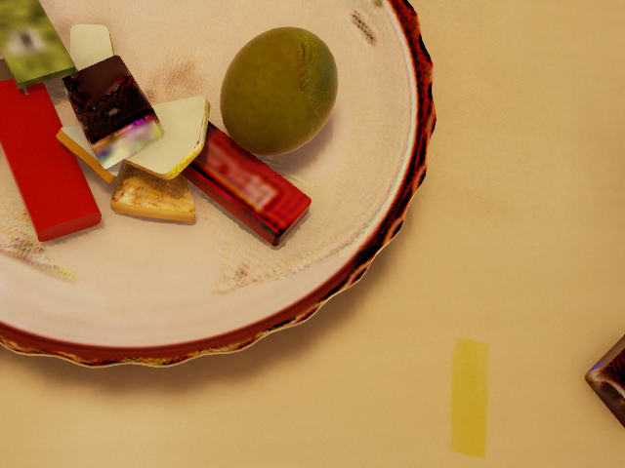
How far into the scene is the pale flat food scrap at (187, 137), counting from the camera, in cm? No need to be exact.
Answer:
31 cm
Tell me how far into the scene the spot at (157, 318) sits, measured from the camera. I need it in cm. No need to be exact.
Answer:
30 cm
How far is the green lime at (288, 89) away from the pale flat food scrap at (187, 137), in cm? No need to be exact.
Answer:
5 cm
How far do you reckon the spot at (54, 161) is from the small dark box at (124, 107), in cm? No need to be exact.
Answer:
4 cm
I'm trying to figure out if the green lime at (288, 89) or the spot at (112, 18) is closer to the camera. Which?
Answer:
The green lime at (288, 89)
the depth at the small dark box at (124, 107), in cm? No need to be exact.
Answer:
31 cm
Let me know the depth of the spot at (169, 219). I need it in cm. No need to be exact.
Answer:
32 cm
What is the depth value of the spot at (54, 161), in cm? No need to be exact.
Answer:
31 cm
